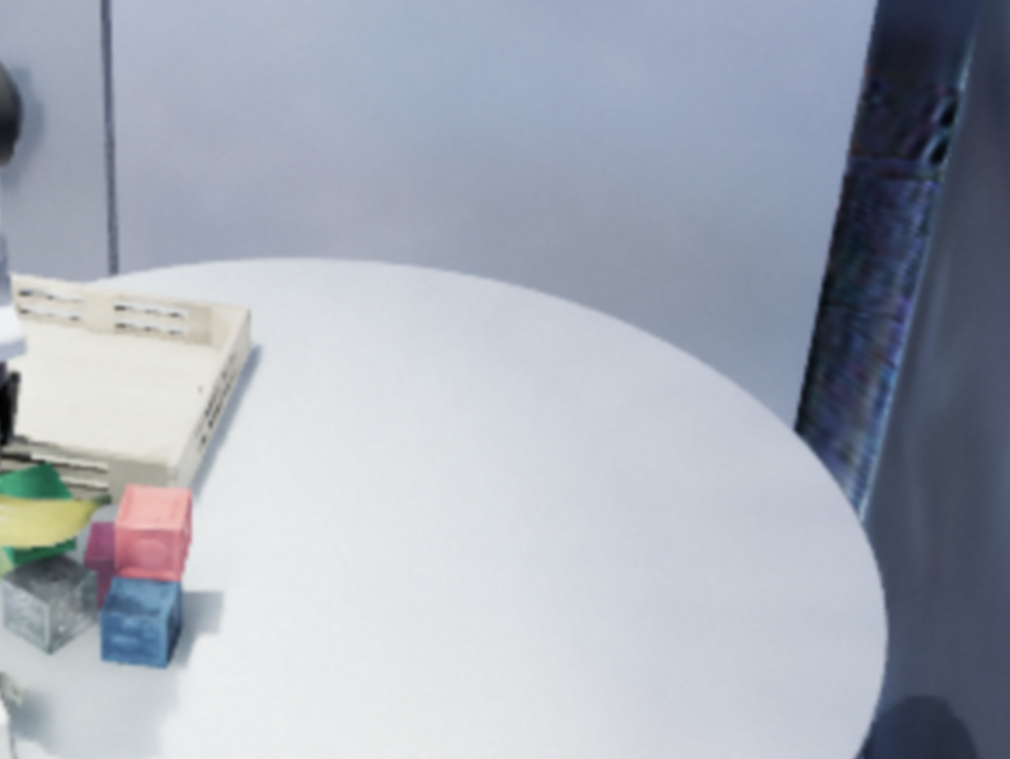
Relative to the camera, the grey cube at [29, 604] sits at a depth of 1.53 m.
Width-wise, the grey cube at [29, 604] comes in at 0.07 m.
